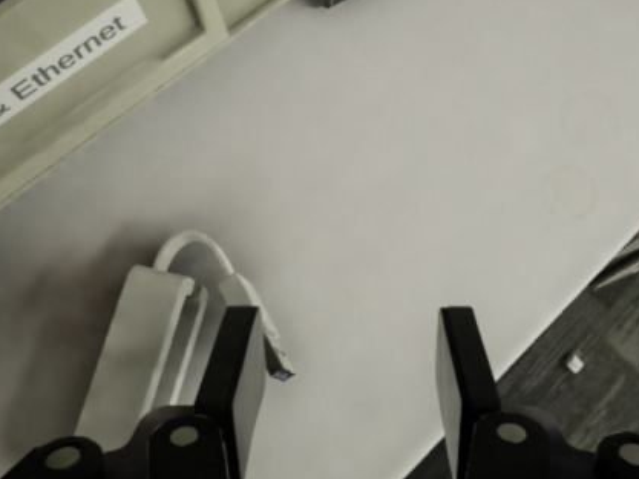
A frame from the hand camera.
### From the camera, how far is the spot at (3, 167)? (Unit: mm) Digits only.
178

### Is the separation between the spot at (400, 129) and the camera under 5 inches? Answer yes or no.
No

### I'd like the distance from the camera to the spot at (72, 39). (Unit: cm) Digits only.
16.1

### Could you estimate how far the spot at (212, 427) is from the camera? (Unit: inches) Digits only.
4.6

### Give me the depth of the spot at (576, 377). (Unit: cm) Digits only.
153.0

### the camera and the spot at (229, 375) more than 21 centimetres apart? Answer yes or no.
No

